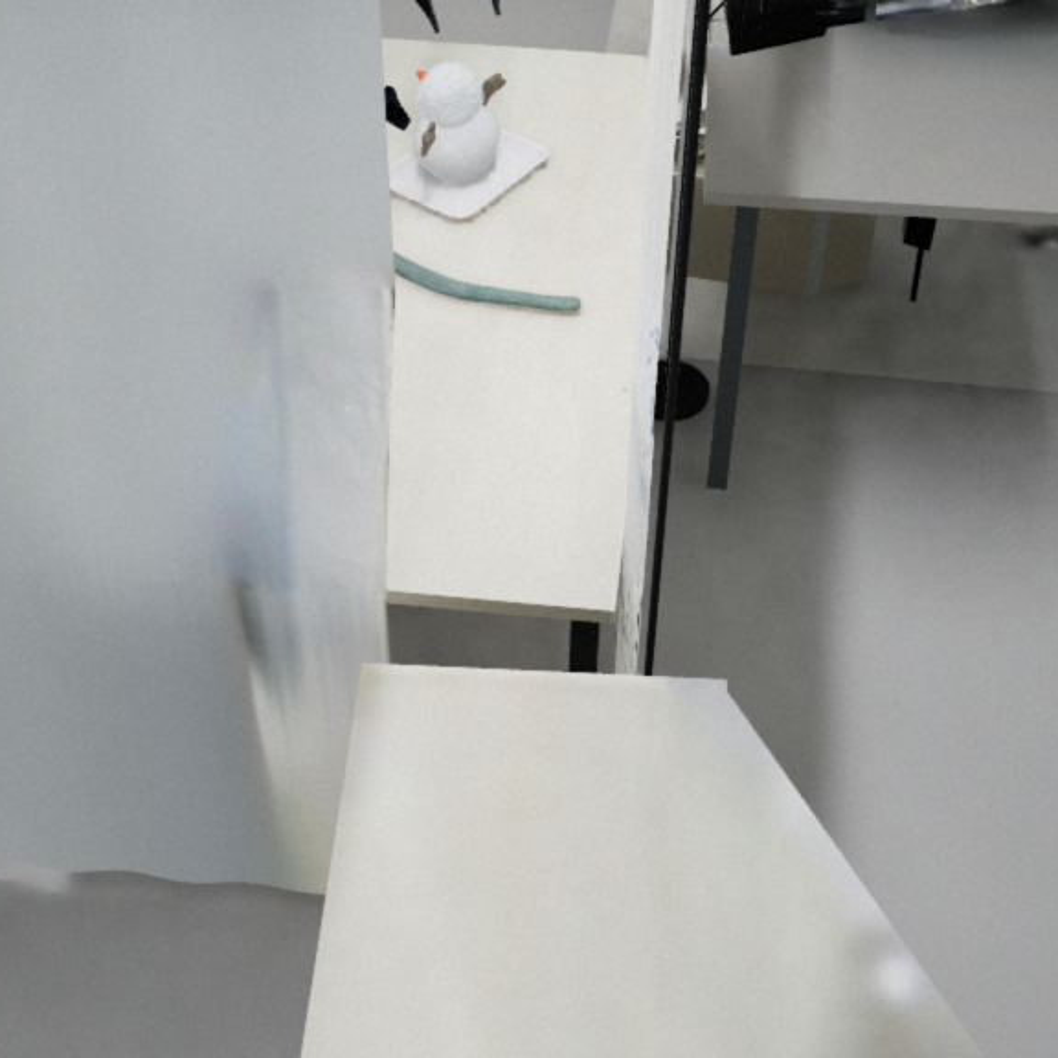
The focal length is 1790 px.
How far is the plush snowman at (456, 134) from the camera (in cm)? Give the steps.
Actual span ~ 19.8 cm
Opposite edges: (453, 183), (462, 64)
Span in the image = sqrt((462 - 453)**2 + (183 - 64)**2) = 119 px
Depth = focal length * actual span / span in the image = 1790 * 19.8 / 119 = 297.8 cm
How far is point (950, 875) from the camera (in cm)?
296.0
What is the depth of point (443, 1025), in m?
1.936
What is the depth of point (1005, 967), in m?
2.838
